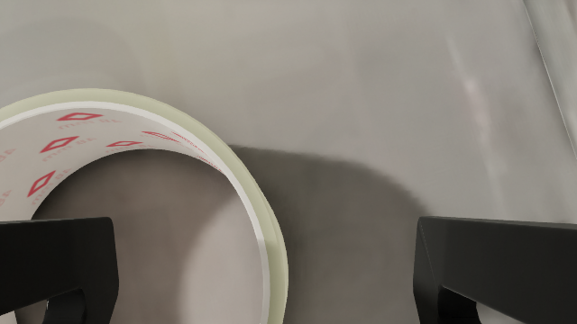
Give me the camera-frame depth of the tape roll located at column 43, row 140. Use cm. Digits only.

13.0

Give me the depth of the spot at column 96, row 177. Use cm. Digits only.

16.2

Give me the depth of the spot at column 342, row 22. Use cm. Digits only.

16.8

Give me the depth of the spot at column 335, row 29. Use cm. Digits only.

16.8

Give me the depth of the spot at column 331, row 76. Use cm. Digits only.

16.6

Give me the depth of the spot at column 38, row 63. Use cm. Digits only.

16.8

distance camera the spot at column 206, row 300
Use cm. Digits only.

15.5

